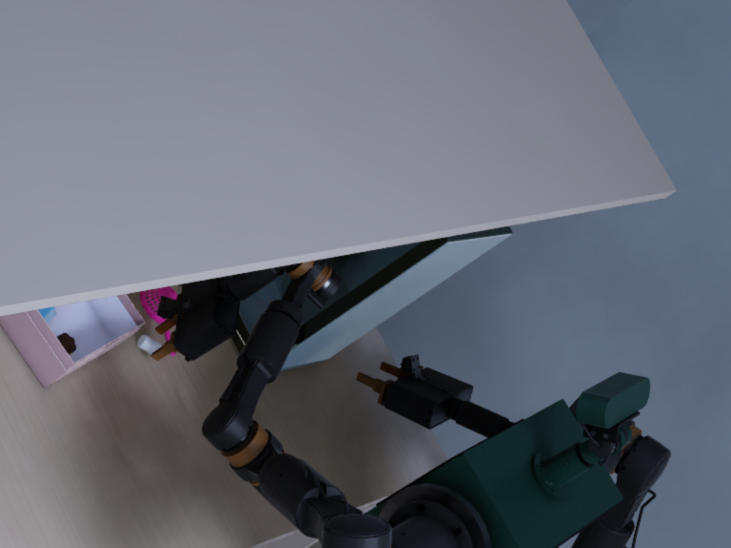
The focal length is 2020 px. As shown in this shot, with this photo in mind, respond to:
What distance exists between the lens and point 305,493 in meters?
2.566

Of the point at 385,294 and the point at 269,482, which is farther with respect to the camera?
the point at 385,294

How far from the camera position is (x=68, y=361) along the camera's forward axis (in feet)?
9.352

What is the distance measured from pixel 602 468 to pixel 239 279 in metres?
0.595

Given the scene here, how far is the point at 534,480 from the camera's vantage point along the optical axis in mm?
2754

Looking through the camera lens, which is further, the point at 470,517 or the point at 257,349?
the point at 257,349

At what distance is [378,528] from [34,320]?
0.672 m

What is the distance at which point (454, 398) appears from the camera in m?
3.326

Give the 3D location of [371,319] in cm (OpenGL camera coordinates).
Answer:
(1.0, -7.3, -327.6)

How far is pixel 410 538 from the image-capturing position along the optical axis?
2.572 meters

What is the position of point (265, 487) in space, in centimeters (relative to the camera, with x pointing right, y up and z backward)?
(-13.2, -28.1, -266.1)

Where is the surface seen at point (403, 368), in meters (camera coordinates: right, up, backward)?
(0.062, -0.157, -3.357)

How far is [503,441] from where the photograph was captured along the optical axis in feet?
9.012

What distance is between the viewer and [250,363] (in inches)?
110.75

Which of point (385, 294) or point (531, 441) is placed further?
point (385, 294)

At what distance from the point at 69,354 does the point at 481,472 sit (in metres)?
0.647

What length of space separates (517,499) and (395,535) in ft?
0.686

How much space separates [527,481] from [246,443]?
0.386m

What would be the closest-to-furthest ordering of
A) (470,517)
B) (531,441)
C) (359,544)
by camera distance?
(359,544) → (470,517) → (531,441)

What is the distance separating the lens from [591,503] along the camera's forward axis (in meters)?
2.834

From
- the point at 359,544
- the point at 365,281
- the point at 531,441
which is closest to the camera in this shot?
the point at 359,544

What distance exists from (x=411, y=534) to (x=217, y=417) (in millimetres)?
340

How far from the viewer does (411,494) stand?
2663 mm
